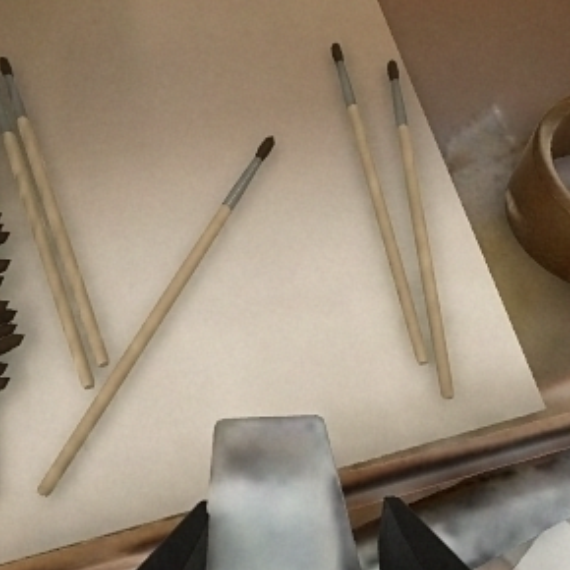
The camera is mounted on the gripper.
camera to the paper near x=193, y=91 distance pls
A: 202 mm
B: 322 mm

B

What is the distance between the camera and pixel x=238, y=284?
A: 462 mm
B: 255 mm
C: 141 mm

B

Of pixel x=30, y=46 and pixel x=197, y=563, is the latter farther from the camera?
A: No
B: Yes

A

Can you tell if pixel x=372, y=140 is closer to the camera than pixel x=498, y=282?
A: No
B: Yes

A

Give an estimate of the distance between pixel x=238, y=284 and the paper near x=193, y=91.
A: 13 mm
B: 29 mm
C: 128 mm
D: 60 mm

C

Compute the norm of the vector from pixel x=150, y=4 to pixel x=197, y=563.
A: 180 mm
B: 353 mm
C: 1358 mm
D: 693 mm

B

